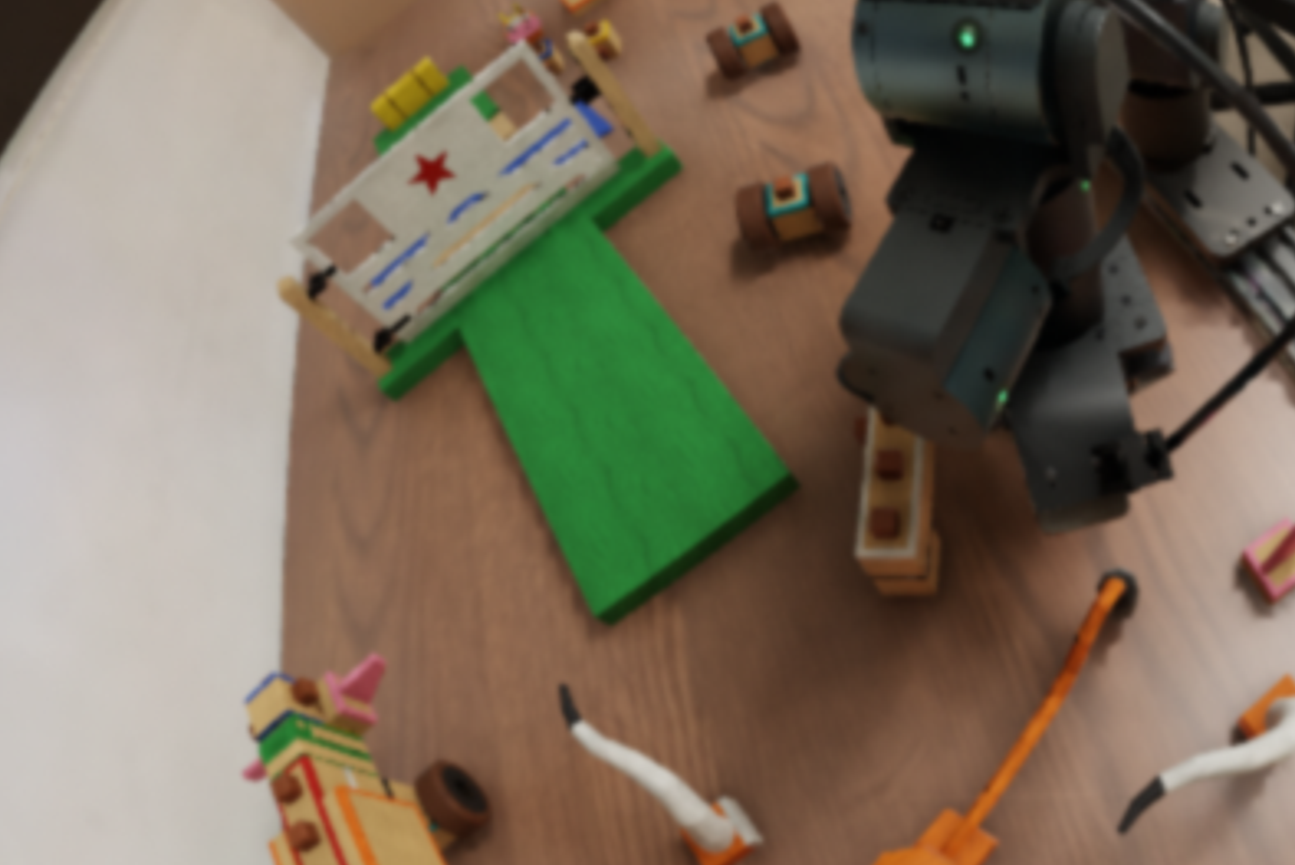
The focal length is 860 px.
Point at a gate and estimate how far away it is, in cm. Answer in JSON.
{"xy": [451, 159], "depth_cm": 68.3}
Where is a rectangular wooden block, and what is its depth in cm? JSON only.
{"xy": [898, 485], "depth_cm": 40.9}
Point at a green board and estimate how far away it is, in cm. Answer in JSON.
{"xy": [606, 445], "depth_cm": 58.8}
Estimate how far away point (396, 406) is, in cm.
78.1
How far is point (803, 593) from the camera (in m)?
0.472
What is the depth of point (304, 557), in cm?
73.5
